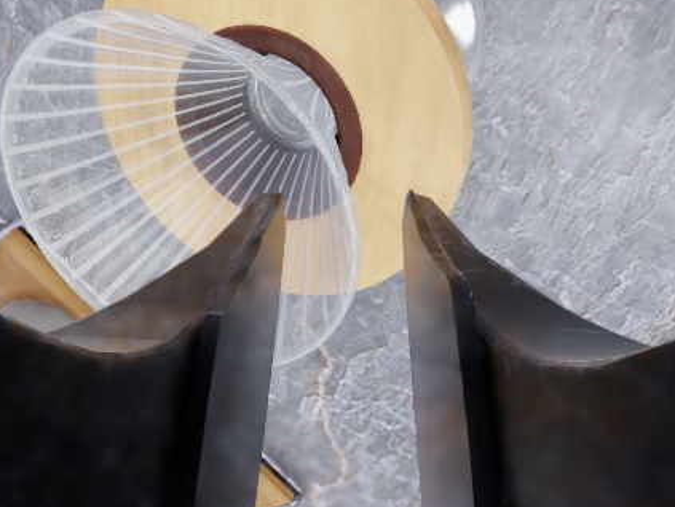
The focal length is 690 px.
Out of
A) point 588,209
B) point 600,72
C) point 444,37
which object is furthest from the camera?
point 588,209

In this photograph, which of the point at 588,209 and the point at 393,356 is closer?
the point at 588,209

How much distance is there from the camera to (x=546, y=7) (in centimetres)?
29.5

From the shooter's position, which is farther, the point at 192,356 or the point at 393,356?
the point at 393,356

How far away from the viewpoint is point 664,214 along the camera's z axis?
0.324m

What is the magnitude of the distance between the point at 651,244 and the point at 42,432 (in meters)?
0.339

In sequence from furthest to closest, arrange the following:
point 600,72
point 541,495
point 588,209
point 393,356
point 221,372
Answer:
point 393,356
point 588,209
point 600,72
point 221,372
point 541,495

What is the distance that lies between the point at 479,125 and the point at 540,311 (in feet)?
0.859

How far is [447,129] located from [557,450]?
0.138 meters

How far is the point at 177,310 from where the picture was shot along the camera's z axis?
0.085m

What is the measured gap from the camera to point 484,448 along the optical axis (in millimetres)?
79

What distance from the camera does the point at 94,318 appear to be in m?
0.081

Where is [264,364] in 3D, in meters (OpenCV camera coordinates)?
(-0.014, 0.020, 0.127)

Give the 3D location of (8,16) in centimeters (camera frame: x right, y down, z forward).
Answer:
(-19.3, -13.9, 40.4)

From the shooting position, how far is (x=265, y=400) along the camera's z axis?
0.133m

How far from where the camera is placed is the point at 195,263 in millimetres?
103

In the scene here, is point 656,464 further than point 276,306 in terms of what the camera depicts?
No

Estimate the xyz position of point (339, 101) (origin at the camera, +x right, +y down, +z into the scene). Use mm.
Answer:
(0, -42, 191)

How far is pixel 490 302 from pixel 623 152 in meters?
0.258

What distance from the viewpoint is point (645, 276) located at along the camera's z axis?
0.344 m

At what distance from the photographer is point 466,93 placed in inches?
7.27

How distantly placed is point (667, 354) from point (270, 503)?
1.791ft

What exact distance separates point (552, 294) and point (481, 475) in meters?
0.308
